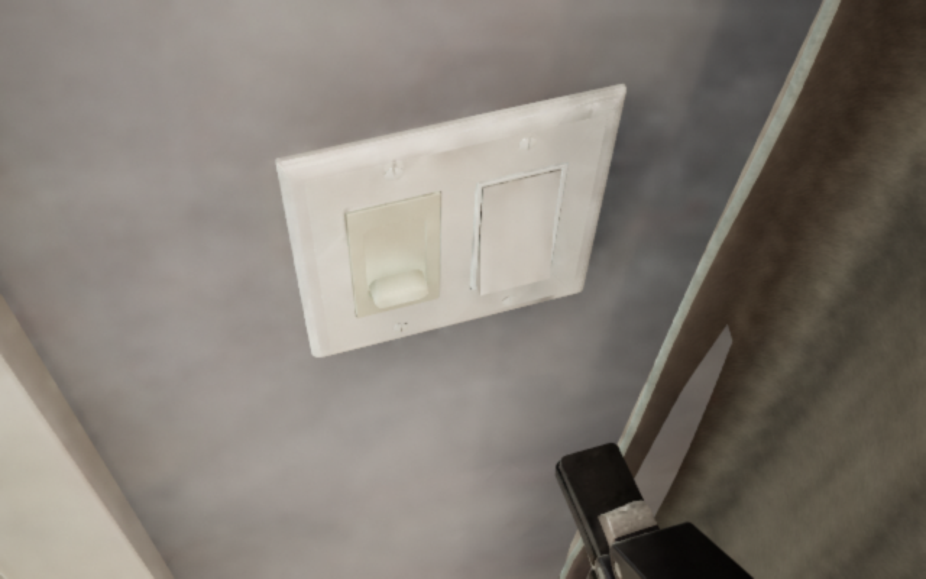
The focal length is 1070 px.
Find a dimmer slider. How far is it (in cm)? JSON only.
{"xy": [391, 296], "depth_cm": 39.4}
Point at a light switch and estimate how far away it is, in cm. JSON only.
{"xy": [524, 210], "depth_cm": 38.5}
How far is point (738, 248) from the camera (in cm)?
46.2
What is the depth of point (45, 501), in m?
0.42
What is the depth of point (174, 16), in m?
0.28
